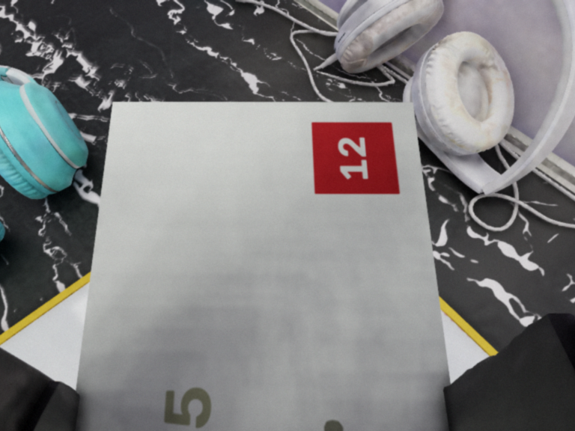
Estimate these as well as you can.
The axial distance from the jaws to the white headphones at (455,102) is 197 mm.
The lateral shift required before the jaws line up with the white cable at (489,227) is 178 mm to the right.
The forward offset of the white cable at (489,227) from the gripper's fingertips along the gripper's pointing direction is 211 mm.
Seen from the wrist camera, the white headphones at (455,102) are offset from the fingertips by 142 mm to the right.
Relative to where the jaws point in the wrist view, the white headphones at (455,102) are 110 mm up.
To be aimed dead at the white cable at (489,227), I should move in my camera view up.
